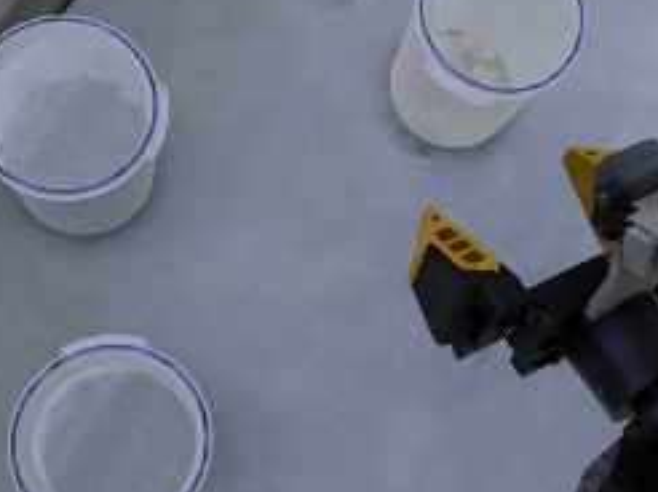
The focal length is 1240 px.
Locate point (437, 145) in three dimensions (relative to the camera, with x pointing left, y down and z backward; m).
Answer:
(-0.073, -0.067, -0.824)

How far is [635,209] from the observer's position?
55.9 centimetres

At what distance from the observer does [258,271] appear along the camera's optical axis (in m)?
0.795

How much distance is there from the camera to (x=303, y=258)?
80.0 cm

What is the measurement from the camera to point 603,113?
2.763 ft

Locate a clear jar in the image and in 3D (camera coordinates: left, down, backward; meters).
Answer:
[418,86], at (-0.055, -0.097, -0.750)

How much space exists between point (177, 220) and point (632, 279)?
0.322 meters

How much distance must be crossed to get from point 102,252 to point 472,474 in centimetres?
27.2

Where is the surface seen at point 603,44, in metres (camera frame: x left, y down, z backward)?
(-0.192, -0.141, -0.852)

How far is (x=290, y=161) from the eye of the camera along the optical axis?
31.94 inches

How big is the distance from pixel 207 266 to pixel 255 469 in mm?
131

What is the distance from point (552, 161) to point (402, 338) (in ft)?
0.526

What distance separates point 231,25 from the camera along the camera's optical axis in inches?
32.46

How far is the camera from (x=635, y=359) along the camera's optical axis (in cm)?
59.8

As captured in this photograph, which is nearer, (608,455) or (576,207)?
(608,455)

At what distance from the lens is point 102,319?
2.555 feet
